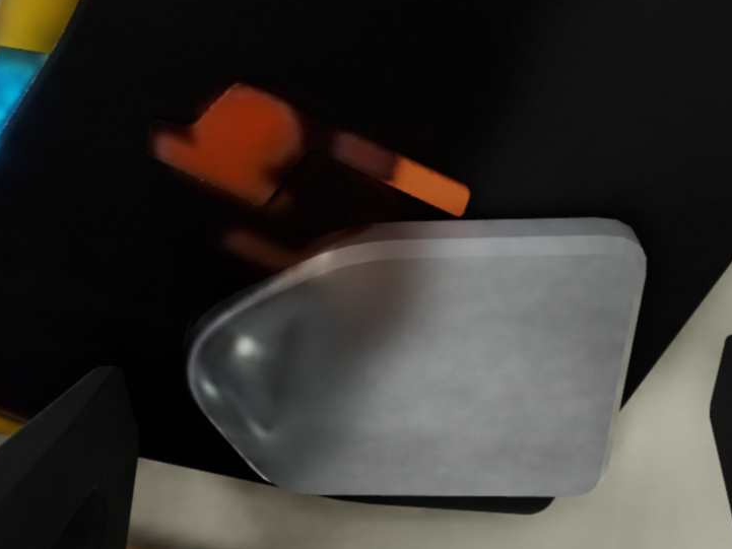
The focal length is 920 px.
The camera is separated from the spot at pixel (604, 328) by 11.1 centimeters.
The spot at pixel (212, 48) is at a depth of 9.3 centimeters.
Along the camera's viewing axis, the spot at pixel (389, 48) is 9.4 centimeters out.
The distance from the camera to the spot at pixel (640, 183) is 10.5 centimeters.
